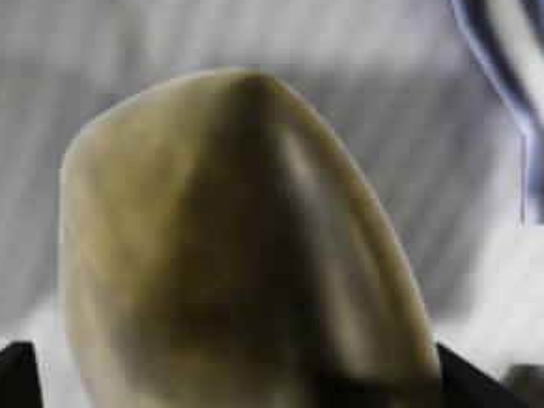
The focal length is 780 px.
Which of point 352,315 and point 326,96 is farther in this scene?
point 326,96

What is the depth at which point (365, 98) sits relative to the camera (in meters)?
0.128

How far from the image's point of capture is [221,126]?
0.288 feet

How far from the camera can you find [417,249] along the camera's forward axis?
0.465 feet

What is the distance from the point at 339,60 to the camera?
12.5cm

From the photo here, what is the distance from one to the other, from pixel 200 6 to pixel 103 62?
0.018m

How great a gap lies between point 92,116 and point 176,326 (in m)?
0.044

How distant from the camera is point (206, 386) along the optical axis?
98mm

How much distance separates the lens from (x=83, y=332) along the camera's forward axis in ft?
0.385

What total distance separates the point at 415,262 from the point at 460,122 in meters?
0.027

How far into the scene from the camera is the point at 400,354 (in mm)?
90

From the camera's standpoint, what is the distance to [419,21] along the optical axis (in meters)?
0.123

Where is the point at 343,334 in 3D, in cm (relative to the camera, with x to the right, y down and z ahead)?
(0.8, 1.5, 8.8)

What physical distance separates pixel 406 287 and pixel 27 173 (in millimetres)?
70

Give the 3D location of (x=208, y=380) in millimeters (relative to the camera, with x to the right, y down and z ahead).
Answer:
(-8, 22, 98)

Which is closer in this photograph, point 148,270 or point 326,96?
point 148,270

